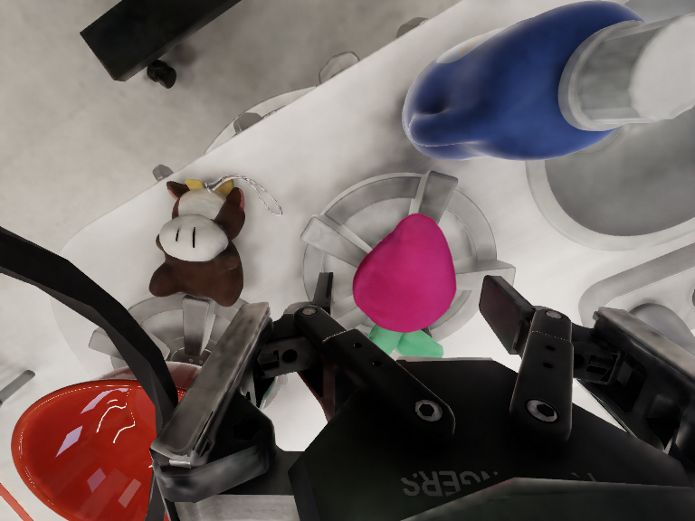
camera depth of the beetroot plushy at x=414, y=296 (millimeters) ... 166
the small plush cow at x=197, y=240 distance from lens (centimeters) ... 17.3
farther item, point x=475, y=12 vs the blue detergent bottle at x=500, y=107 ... point x=475, y=12
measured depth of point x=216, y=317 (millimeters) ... 235
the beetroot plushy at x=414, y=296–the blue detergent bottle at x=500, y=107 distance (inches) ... 3.8
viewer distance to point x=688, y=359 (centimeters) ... 8.8
